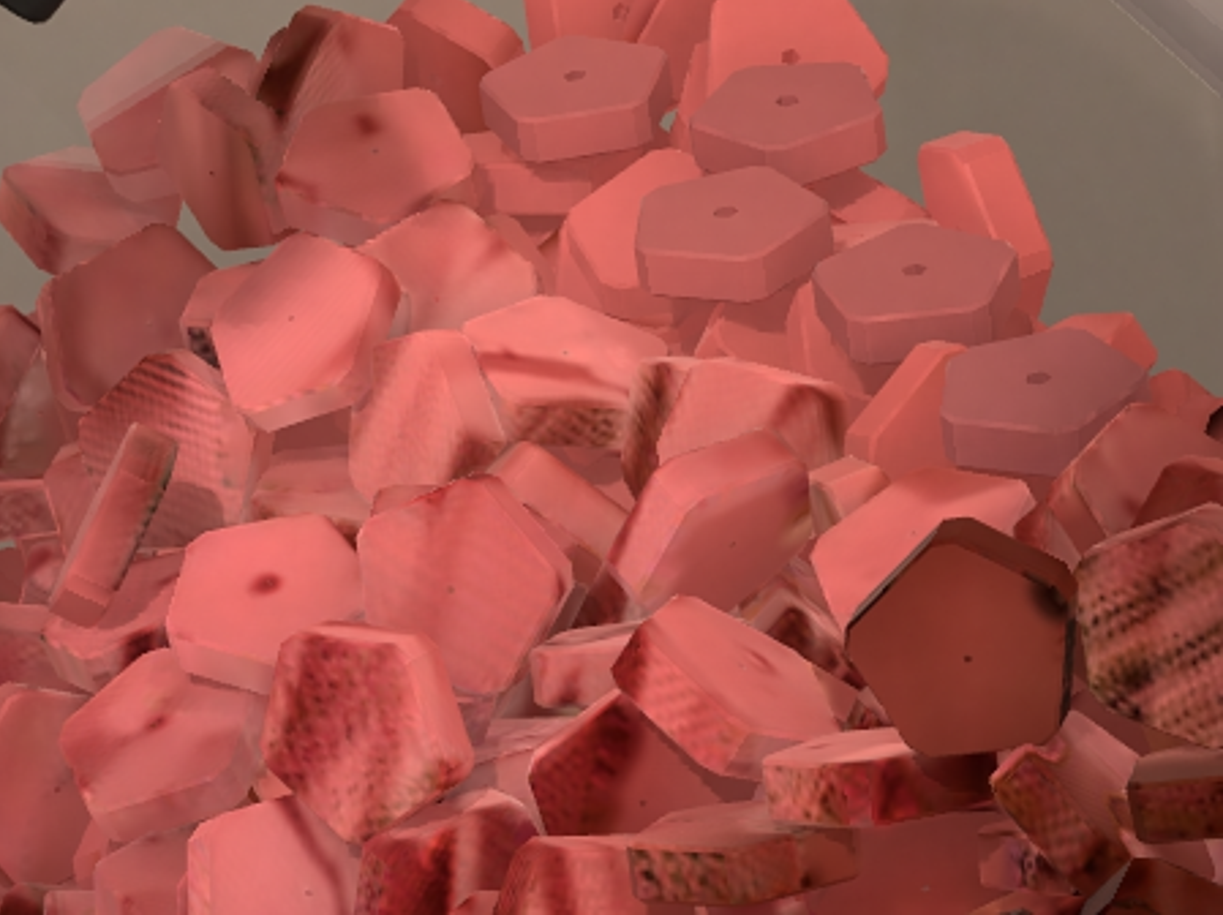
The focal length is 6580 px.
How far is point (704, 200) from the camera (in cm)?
52.5
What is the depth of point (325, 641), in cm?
47.4
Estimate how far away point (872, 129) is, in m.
0.535
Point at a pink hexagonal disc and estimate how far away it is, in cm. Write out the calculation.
Pixel: (916, 298)
Endpoints: (817, 312), (1018, 268)
Size in pixels = sqrt((1018 - 817)^2 + (312 - 268)^2) = 206 px
Real size: about 1.6 cm
Depth = focal length * real size / size in pixels = 6580 * 1.6 / 206 = 51.1 cm
